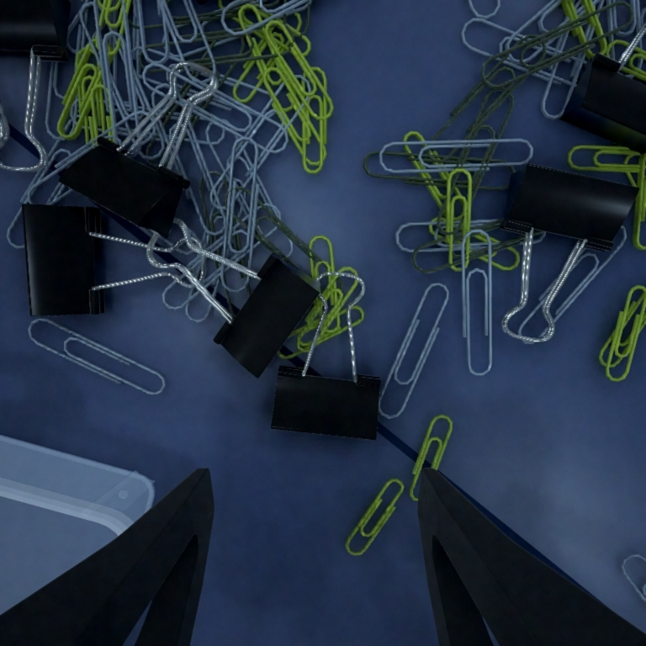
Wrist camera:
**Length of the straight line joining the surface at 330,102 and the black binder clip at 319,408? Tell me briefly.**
That's roughly 9.2 centimeters.

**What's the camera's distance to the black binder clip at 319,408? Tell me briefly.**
The black binder clip at 319,408 sits about 14.1 centimeters away.

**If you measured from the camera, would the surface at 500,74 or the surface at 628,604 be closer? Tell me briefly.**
It's the surface at 500,74.

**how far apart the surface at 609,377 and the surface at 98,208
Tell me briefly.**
About 16.9 centimeters.

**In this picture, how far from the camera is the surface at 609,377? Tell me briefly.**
The depth is 14.6 centimeters.

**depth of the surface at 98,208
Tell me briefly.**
Maybe 14.4 centimeters.

